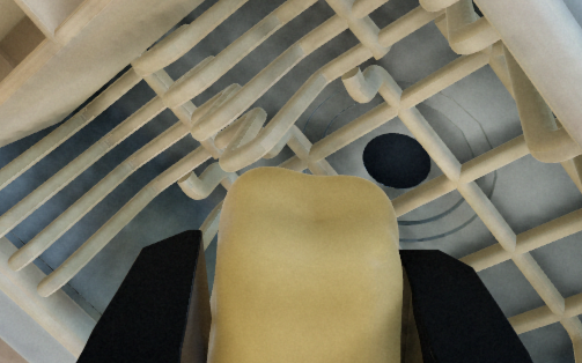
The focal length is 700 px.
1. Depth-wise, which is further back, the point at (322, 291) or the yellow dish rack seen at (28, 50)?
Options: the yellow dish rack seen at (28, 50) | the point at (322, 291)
the yellow dish rack seen at (28, 50)
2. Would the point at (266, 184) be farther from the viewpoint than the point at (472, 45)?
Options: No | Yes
Yes
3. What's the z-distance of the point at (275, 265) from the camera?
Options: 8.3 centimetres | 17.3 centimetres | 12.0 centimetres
12.0 centimetres
